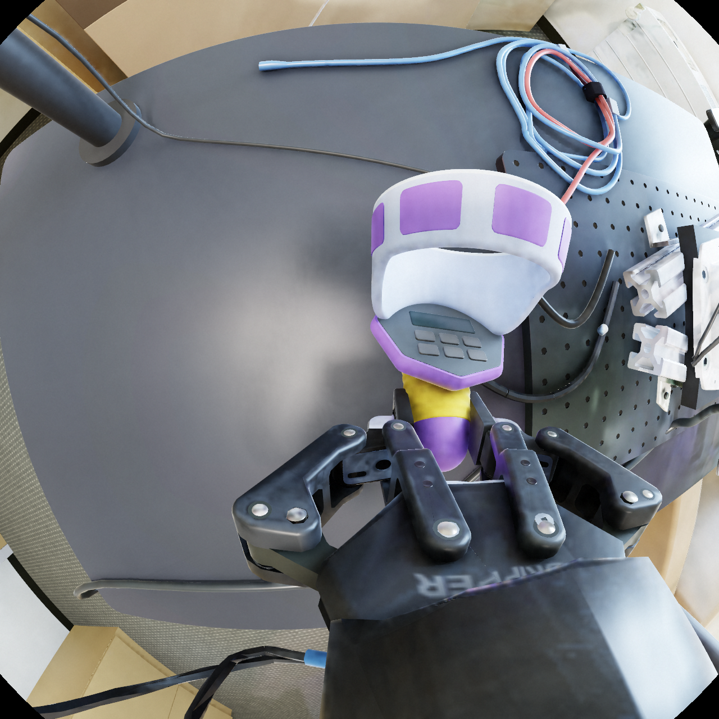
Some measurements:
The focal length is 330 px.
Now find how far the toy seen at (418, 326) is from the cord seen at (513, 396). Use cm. 11.4 centimetres.
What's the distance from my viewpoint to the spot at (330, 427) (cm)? 24.2 centimetres.
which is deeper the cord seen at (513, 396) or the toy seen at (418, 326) The cord.
